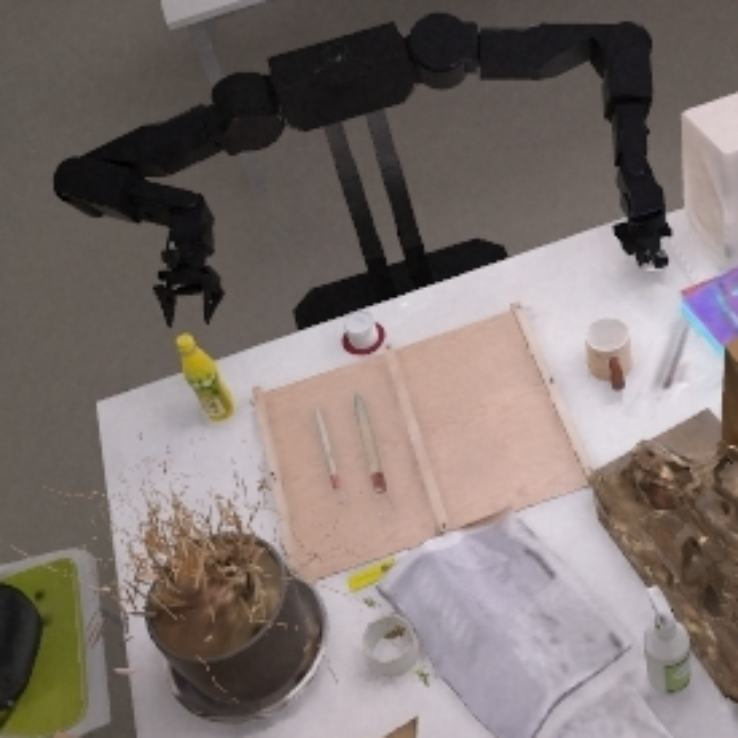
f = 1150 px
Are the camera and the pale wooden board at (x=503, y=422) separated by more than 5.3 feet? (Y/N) Y.
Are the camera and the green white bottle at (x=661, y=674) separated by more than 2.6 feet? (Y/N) Y.
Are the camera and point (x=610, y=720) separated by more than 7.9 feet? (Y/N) N.
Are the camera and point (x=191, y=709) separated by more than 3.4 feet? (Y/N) Y.
